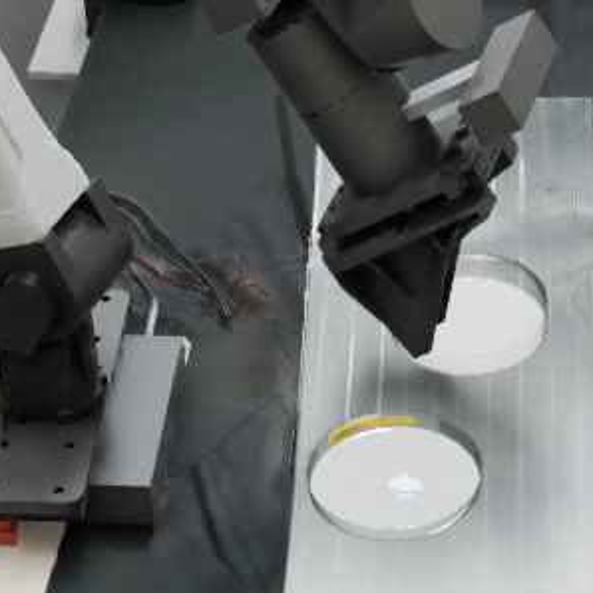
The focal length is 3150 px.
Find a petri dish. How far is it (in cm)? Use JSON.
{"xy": [412, 492], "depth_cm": 169.3}
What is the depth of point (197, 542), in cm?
189.6
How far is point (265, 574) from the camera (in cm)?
187.5
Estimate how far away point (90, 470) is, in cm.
189.1
